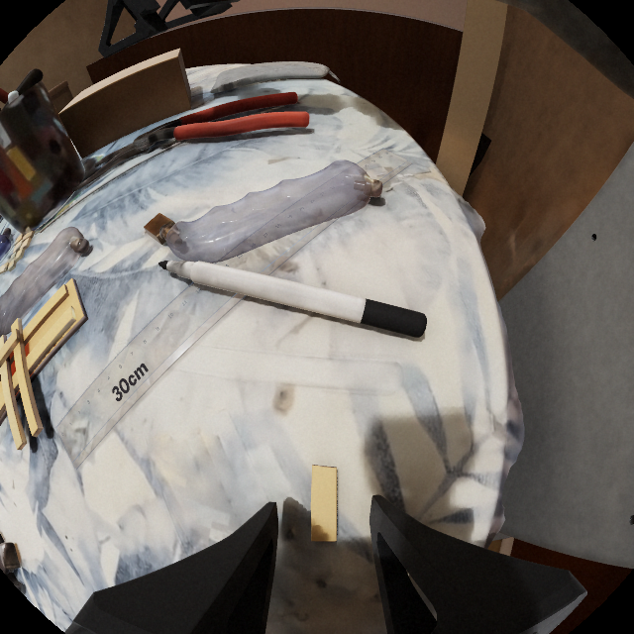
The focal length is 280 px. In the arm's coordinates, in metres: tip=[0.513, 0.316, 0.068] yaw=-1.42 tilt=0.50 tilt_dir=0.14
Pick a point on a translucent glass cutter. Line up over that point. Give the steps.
Translucent glass cutter: at (280, 218)
Going straight down, the gripper lands at: (323, 506)
Error right in the image: about -0.022 m
Error up in the image: about 0.137 m
Image right, in the arm's axes = (cos(yaw), sin(yaw)) = (cos(-1.42), sin(-1.42)) = (0.150, -0.989)
Image up, in the arm's axes = (-sin(yaw), cos(yaw)) = (0.989, 0.150)
Move = error right * image right + error up * image up = -0.022 * (0.150, -0.989) + 0.137 * (0.989, 0.150) = (0.132, 0.042) m
Goal = tip + move = (0.513, 0.316) + (0.132, 0.042) = (0.645, 0.358) m
Distance to move = sqrt(0.132^2 + 0.042^2) = 0.139 m
Lined up to begin with (within 0.02 m)? 0.139 >= 0.02, so no
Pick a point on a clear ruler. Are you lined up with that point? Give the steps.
Clear ruler: at (101, 393)
Going straight down, the gripper lands at: (323, 506)
Error right in the image: about -0.117 m
Error up in the image: about 0.041 m
Image right, in the arm's axes = (cos(yaw), sin(yaw)) = (cos(-1.42), sin(-1.42)) = (0.150, -0.989)
Image up, in the arm's axes = (-sin(yaw), cos(yaw)) = (0.989, 0.150)
Move = error right * image right + error up * image up = -0.117 * (0.150, -0.989) + 0.041 * (0.989, 0.150) = (0.023, 0.122) m
Goal = tip + move = (0.513, 0.316) + (0.023, 0.122) = (0.536, 0.438) m
Distance to move = sqrt(0.023^2 + 0.122^2) = 0.124 m
Lined up (within 0.02 m)? 0.124 >= 0.02, so no
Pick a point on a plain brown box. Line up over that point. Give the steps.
Plain brown box: at (163, 73)
Going straight down, the gripper lands at: (323, 506)
Error right in the image: about -0.179 m
Error up in the image: about 0.371 m
Image right, in the arm's axes = (cos(yaw), sin(yaw)) = (cos(-1.42), sin(-1.42)) = (0.150, -0.989)
Image up, in the arm's axes = (-sin(yaw), cos(yaw)) = (0.989, 0.150)
Move = error right * image right + error up * image up = -0.179 * (0.150, -0.989) + 0.371 * (0.989, 0.150) = (0.340, 0.233) m
Goal = tip + move = (0.513, 0.316) + (0.340, 0.233) = (0.853, 0.549) m
Distance to move = sqrt(0.340^2 + 0.233^2) = 0.412 m
Lined up to begin with (within 0.02 m)? 0.412 >= 0.02, so no
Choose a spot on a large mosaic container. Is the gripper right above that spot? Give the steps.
Large mosaic container: at (41, 182)
Going straight down, the gripper lands at: (323, 506)
Error right in the image: about -0.264 m
Error up in the image: about 0.208 m
Image right, in the arm's axes = (cos(yaw), sin(yaw)) = (cos(-1.42), sin(-1.42)) = (0.150, -0.989)
Image up, in the arm's axes = (-sin(yaw), cos(yaw)) = (0.989, 0.150)
Move = error right * image right + error up * image up = -0.264 * (0.150, -0.989) + 0.208 * (0.989, 0.150) = (0.166, 0.292) m
Goal = tip + move = (0.513, 0.316) + (0.166, 0.292) = (0.679, 0.608) m
Distance to move = sqrt(0.166^2 + 0.292^2) = 0.336 m
Lined up (within 0.02 m)? 0.336 >= 0.02, so no
